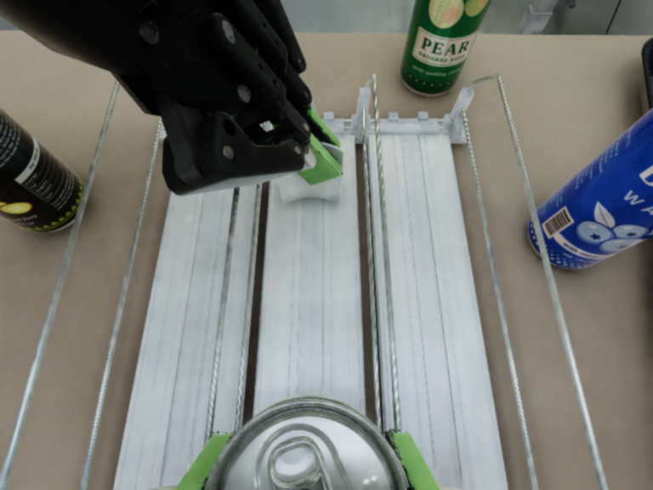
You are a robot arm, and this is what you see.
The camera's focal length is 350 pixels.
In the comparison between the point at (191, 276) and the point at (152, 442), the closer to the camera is the point at (152, 442).
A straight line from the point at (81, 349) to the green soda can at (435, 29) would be 12.8 inches long.
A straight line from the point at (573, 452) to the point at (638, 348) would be 3.3 inches long.
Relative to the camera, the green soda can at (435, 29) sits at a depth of 10.0 inches.
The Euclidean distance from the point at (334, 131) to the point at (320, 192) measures 2.4 inches.
